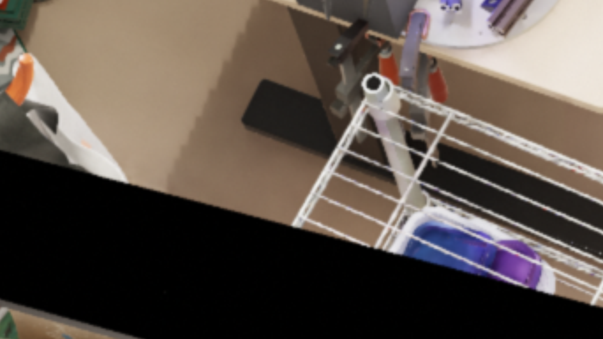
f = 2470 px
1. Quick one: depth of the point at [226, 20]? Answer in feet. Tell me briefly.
Looks like 12.9 ft.
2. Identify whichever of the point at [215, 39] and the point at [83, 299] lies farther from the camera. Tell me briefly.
It's the point at [215, 39].
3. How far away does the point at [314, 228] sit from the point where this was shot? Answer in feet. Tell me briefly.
That's 12.3 ft.
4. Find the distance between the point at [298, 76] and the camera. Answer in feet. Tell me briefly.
Roughly 12.7 ft from the viewpoint.
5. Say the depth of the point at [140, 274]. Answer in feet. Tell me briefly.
About 3.5 ft from the camera.
